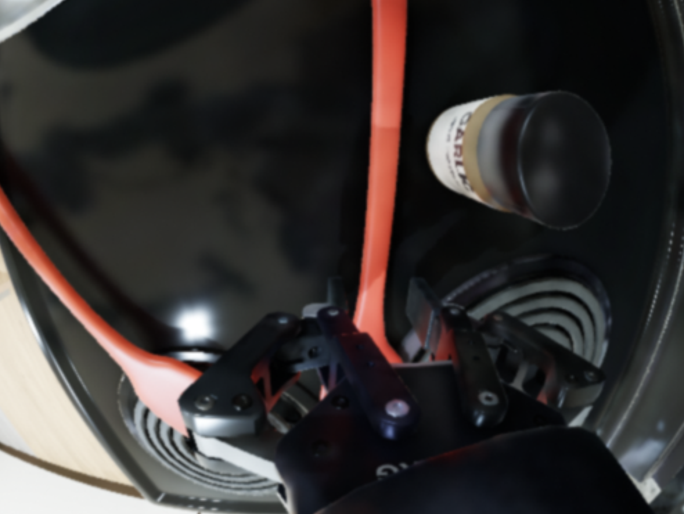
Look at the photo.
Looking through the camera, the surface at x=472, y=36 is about 13.5 cm away.
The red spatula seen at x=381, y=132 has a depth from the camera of 14.0 cm.
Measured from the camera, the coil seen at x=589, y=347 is 19.5 cm away.
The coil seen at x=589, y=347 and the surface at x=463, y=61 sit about 22.0 cm from each other.
